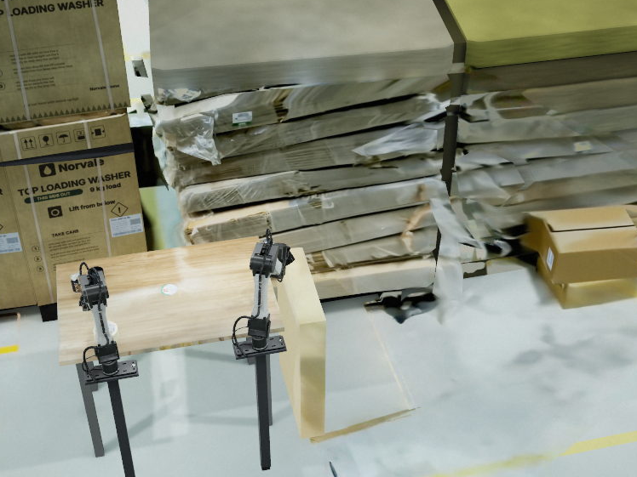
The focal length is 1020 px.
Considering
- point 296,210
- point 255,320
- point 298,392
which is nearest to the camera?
point 255,320

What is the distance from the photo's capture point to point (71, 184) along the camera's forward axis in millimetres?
4873

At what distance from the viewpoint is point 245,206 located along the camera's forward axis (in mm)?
4963

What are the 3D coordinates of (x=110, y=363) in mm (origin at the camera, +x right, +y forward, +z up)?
(-814, 3990, -490)

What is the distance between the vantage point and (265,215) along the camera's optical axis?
4.923 m

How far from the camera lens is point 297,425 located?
4.830 m

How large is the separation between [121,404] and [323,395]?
3.120 ft

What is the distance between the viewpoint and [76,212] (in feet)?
16.348

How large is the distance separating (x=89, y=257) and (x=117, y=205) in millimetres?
343

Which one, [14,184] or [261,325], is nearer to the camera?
[261,325]

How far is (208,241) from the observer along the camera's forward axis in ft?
16.248

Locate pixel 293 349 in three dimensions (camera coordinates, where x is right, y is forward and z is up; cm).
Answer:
(-11.3, 460.0, -50.3)

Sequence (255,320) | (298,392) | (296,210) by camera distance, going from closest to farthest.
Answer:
(255,320) → (298,392) → (296,210)

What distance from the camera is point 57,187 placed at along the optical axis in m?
4.862

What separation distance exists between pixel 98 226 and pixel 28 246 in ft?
1.149

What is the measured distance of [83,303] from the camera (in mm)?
4066

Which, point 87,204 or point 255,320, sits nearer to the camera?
point 255,320

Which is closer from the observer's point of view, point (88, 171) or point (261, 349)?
point (261, 349)

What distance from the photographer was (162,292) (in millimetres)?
4427

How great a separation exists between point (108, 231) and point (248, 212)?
0.745 metres

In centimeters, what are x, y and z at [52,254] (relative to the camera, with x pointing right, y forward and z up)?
(-133.0, 509.9, -8.1)

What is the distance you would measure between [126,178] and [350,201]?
3.585 feet

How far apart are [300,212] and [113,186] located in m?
0.915
